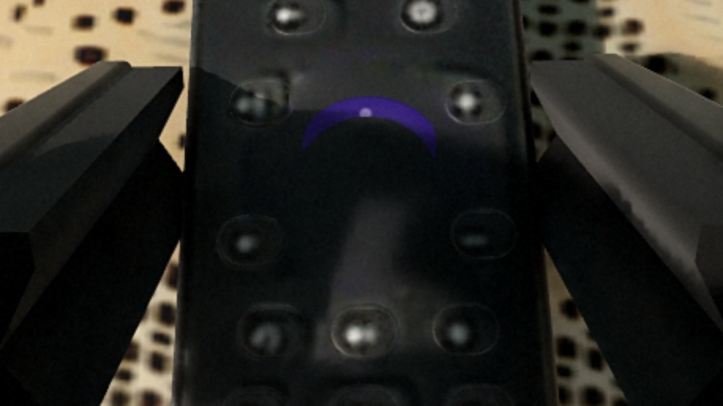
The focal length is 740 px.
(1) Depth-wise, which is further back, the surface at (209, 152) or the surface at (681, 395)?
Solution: surface at (209, 152)
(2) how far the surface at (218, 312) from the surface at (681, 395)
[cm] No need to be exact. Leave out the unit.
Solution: 6
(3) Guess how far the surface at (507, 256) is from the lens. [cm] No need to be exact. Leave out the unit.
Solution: 10
